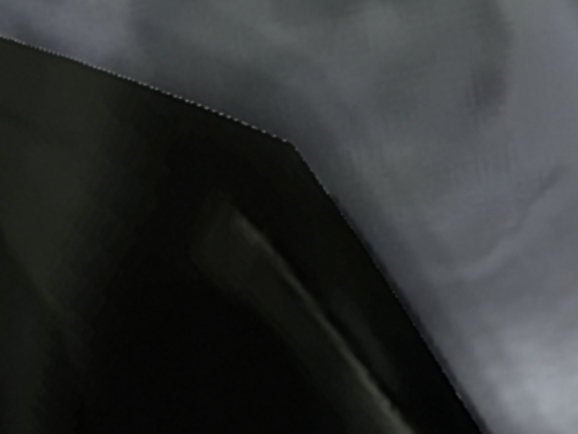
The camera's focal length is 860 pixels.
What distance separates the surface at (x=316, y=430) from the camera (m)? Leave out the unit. 0.17
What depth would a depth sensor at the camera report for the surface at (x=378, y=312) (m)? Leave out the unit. 0.17
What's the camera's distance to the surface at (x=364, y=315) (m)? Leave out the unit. 0.17
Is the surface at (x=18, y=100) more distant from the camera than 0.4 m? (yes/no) No
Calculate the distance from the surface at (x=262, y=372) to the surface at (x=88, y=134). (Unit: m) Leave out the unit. 0.06
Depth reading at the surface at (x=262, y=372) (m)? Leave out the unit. 0.16
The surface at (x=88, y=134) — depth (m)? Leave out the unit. 0.16
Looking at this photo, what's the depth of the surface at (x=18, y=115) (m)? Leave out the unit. 0.16
